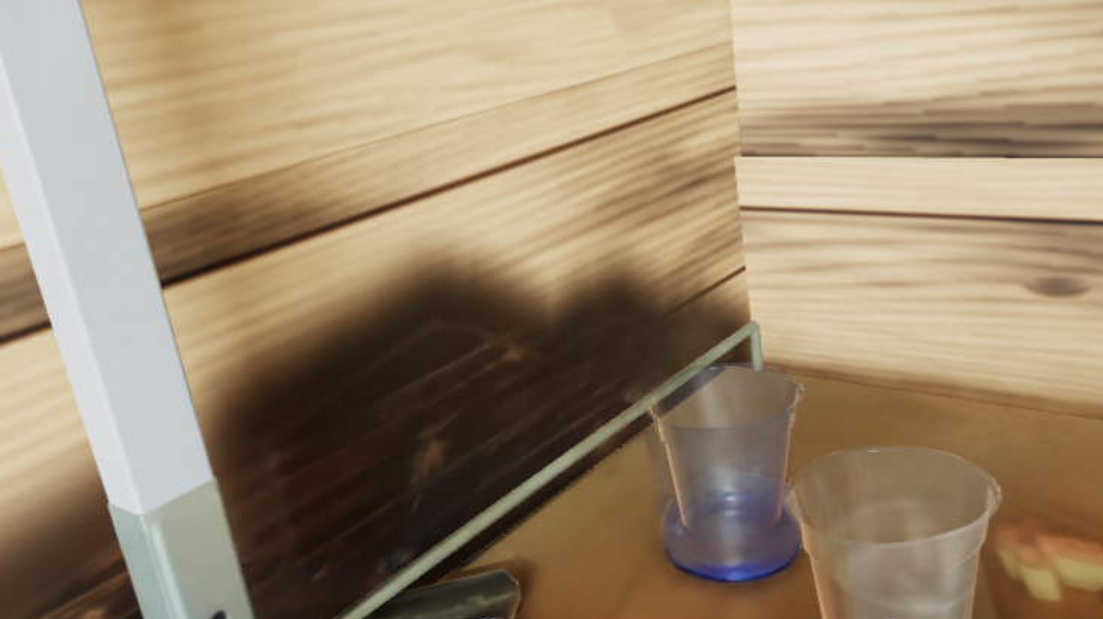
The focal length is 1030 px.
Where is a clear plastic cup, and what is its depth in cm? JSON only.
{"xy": [904, 550], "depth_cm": 30.0}
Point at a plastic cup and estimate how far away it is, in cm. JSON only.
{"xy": [714, 535], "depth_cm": 42.6}
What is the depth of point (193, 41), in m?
0.41
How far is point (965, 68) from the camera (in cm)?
62.0
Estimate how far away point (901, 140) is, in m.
0.66
